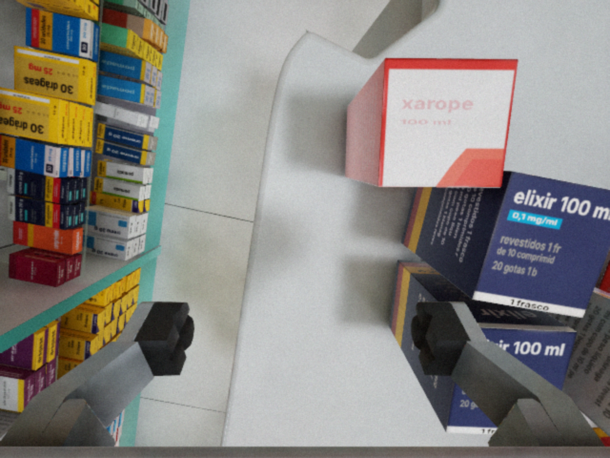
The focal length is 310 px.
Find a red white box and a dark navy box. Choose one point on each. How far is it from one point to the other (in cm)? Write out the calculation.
Red white box: pixel (425, 146), depth ~ 14.6 cm
Dark navy box: pixel (553, 228), depth ~ 15.3 cm
Difference in the image plane ~ 7.7 cm
Depth difference = 15.3 - 14.6 = 0.7 cm
Straight-line distance = sqrt(difference in the image plane**2 + depth difference**2) = sqrt(7.7**2 + 0.7**2) = 7.7 cm
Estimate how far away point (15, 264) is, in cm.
62.3
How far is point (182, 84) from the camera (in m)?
0.94
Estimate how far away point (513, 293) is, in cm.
16.0
